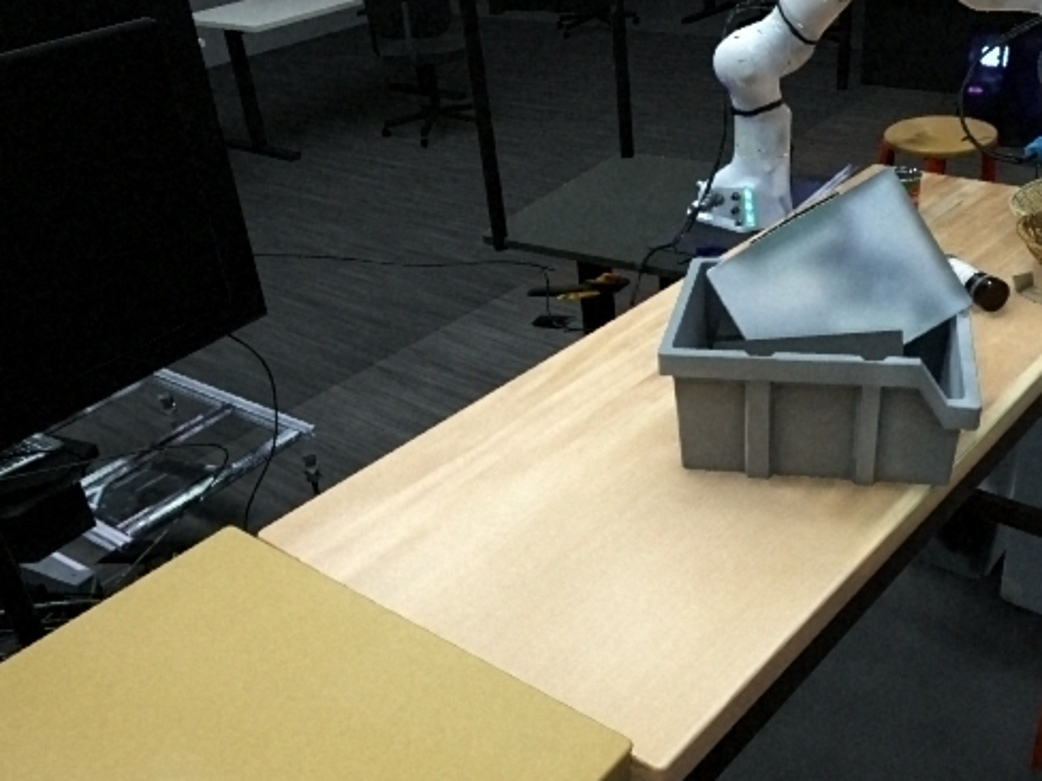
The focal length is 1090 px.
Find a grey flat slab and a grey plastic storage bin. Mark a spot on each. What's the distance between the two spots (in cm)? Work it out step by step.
Grey flat slab: pixel (878, 248), depth ~ 134.0 cm
Grey plastic storage bin: pixel (867, 425), depth ~ 120.3 cm
Offset across the image ~ 22.7 cm
Depth offset = 134.0 - 120.3 = 13.7 cm
Straight-line distance = sqrt(offset across the image**2 + depth offset**2) = sqrt(22.7**2 + 13.7**2) = 26.5 cm
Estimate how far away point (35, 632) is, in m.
1.930
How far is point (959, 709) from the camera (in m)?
2.278
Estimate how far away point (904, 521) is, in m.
1.204
